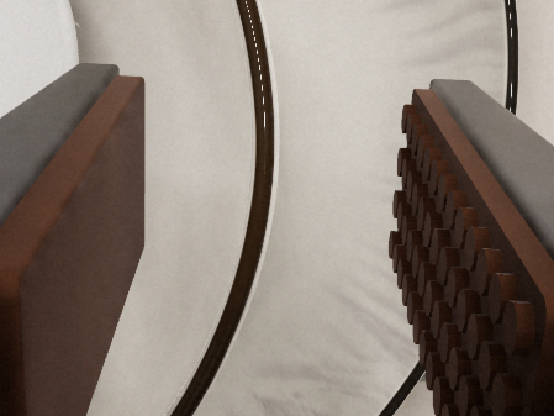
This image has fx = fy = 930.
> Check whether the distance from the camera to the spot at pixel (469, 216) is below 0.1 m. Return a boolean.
true
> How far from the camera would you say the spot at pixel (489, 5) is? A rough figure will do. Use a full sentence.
From the viewpoint of this photo, the spot at pixel (489, 5) is 0.14 m away.
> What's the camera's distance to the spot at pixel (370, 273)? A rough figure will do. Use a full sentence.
The camera depth at the spot at pixel (370, 273) is 0.16 m.
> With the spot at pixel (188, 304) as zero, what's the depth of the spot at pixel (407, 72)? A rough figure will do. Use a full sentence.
Seen from the camera, the spot at pixel (407, 72) lies further off than the spot at pixel (188, 304) by about 0.02 m.
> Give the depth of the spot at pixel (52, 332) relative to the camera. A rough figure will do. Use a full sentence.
From where the picture was taken, the spot at pixel (52, 332) is about 0.06 m away.
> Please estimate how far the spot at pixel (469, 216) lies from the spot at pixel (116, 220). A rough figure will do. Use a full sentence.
As the crow flies, the spot at pixel (469, 216) to the spot at pixel (116, 220) is 0.03 m.
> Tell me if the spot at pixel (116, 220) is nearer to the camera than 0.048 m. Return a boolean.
false
